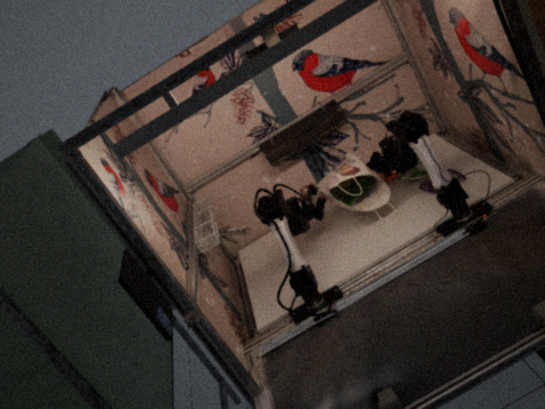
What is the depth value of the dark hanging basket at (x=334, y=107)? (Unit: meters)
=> roughly 2.6 m
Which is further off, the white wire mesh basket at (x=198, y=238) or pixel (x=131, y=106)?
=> the white wire mesh basket at (x=198, y=238)
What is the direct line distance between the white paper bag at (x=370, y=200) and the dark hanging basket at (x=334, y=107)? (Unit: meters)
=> roughly 0.5 m
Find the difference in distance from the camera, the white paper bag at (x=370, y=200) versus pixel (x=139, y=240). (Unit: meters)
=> roughly 0.8 m
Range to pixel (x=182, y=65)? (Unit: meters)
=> roughly 2.5 m
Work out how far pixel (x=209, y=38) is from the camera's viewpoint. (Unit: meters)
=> roughly 2.5 m
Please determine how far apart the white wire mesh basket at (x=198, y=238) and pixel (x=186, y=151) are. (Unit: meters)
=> roughly 0.5 m
